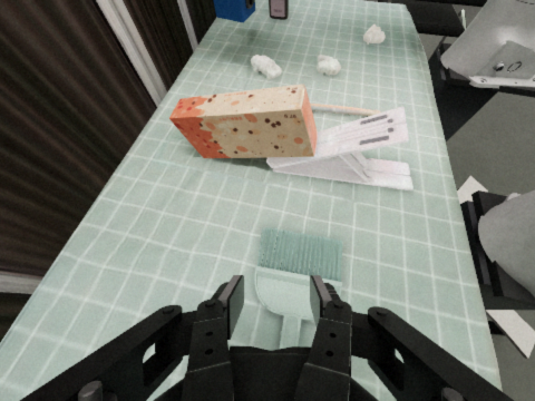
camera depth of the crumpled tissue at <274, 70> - 49.8cm
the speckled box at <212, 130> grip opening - 10.1cm
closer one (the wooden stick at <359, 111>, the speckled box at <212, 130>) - the speckled box
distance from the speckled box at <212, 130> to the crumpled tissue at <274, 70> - 28.7cm
